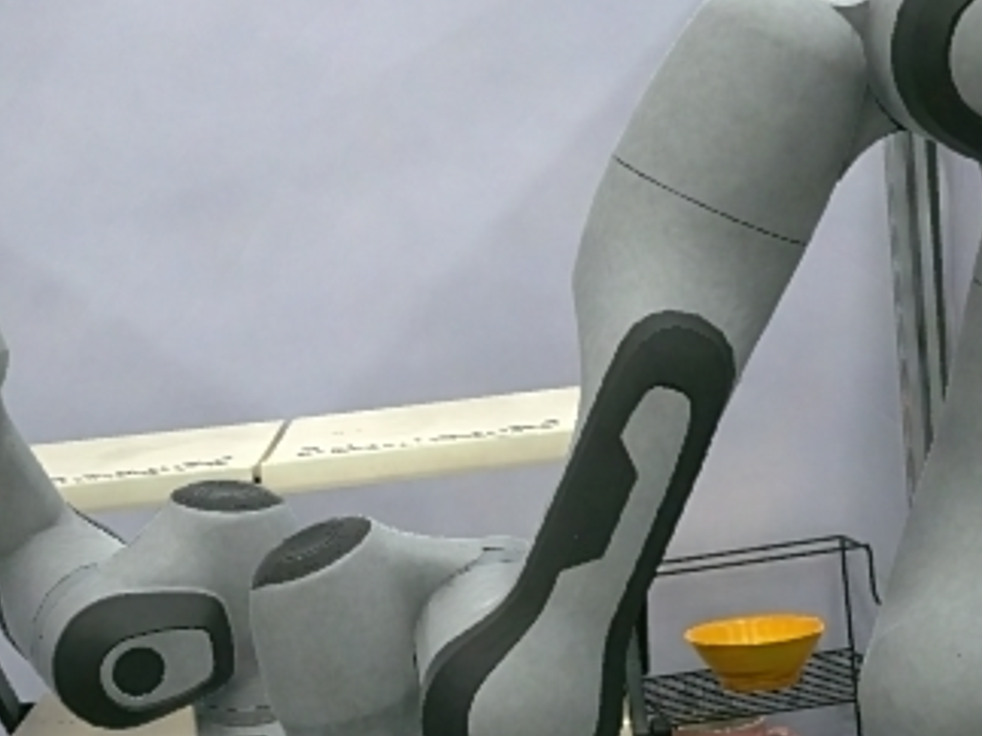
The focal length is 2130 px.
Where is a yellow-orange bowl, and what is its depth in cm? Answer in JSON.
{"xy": [737, 661], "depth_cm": 183.5}
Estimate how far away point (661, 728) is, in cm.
146.8
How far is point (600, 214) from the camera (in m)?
1.072
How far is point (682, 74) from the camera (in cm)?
104.3
